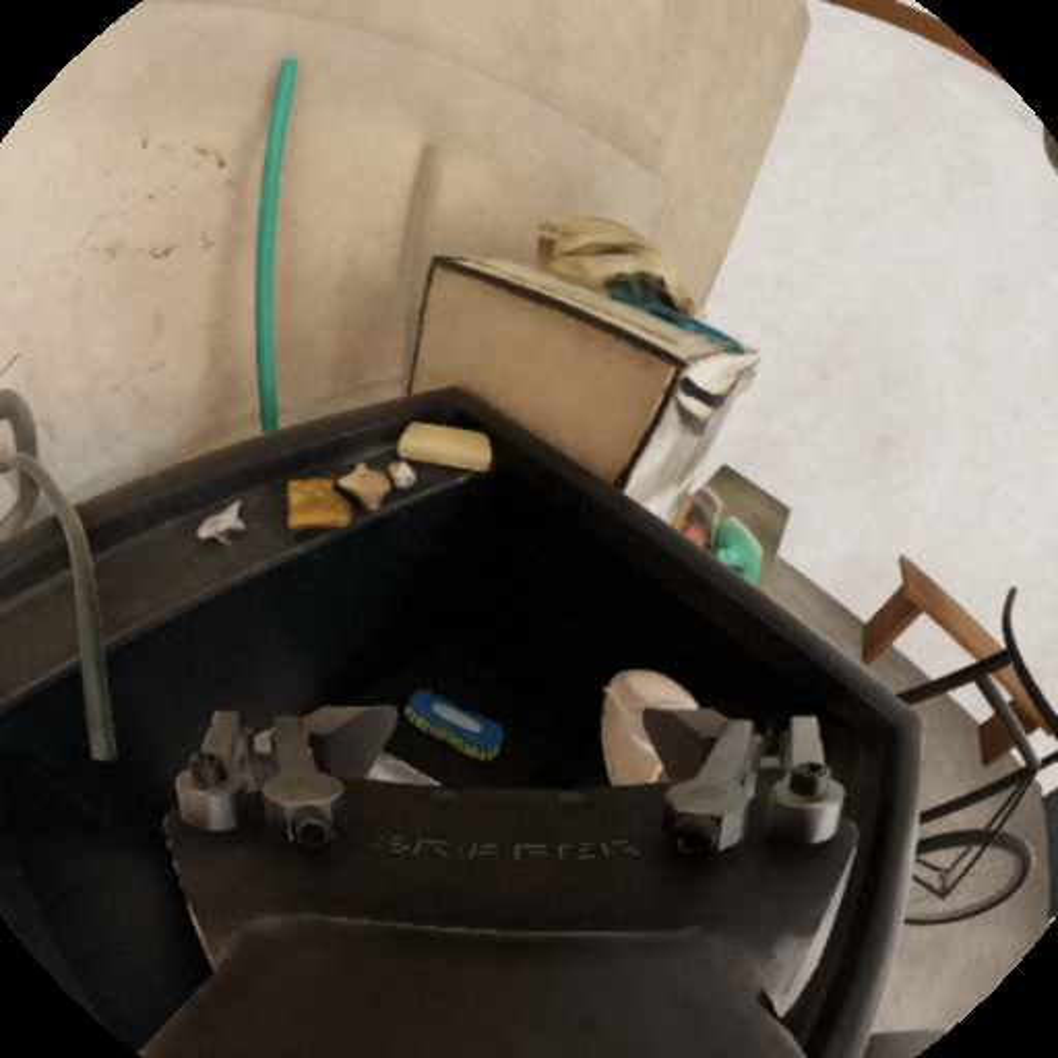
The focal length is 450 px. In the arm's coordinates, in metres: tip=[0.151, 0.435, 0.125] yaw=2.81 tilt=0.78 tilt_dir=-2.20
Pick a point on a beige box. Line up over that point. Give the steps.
Beige box: at (511, 354)
Going straight down, the gripper lands at: (455, 814)
Gap right in the image ≈ -0.016 m, after correcting for the viewing angle (in raw pixels, the point is right of the landing spot)
Gap up in the image ≈ 0.375 m
Image right, in the arm's axes = (cos(yaw), sin(yaw)) = (cos(2.81), sin(2.81)) = (-0.946, 0.326)
Image up, in the arm's axes = (-sin(yaw), cos(yaw)) = (-0.326, -0.946)
Move = gap right × image right + gap up × image up = -0.016 × (-0.946, 0.326) + 0.375 × (-0.326, -0.946) = (-0.107, -0.360) m
Goal = tip + move = (0.151, 0.435) + (-0.107, -0.360) = (0.044, 0.075) m
Distance to move = √((-0.107)² + (-0.360)²) = 0.376 m
Already lined up (within 0.02 m)? 0.376 ≥ 0.02, so no
